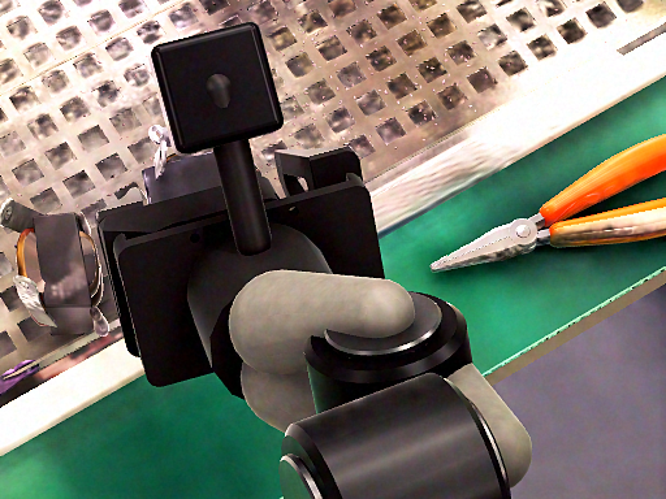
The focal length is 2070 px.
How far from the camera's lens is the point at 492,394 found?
0.705 meters

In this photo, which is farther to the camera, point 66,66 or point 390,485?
point 66,66

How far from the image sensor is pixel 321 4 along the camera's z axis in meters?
1.006

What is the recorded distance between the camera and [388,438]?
0.661 metres

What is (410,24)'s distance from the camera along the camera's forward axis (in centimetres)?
100.3

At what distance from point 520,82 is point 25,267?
0.836 feet

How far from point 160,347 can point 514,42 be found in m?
0.275

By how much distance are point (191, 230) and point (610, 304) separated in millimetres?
243

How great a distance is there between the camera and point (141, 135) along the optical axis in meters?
0.974

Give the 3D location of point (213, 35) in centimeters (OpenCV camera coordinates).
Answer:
(-4.4, -7.9, 76.6)

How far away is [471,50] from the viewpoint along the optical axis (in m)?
1.002

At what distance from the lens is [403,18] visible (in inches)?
39.71

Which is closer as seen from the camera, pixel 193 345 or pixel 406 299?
pixel 406 299

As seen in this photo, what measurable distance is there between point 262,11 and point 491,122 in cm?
12.8

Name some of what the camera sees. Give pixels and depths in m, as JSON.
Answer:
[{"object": "orange handled pliers", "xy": [524, 231], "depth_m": 0.948}]

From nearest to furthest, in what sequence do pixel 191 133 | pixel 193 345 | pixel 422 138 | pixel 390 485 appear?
pixel 390 485, pixel 191 133, pixel 193 345, pixel 422 138

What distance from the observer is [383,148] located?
974mm

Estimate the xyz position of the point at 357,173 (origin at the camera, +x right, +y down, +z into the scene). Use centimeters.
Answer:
(1.0, -3.1, 84.0)
